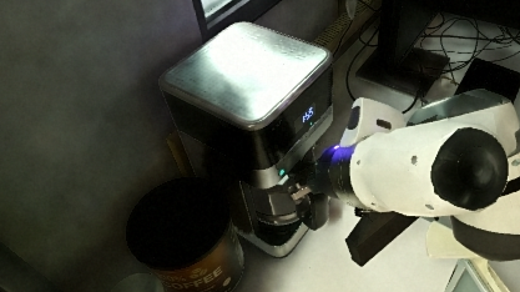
the coffee canister located at 183,214 how wide
0.163 meters
For this image, determine the depth of the coffee canister located at 183,214.
0.638 meters
